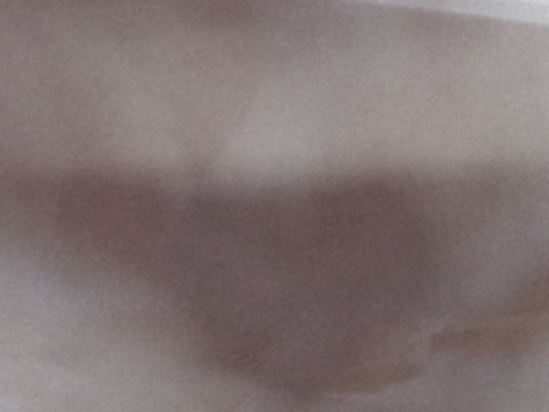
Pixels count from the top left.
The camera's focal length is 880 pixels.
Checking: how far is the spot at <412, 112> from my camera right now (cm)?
8.4 cm

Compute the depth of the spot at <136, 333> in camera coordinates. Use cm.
10.8 cm

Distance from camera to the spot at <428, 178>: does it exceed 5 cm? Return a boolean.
True

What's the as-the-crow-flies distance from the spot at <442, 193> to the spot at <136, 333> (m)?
0.041 m

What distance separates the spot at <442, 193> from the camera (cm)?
9.1 cm

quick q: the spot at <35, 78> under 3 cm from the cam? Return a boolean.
False

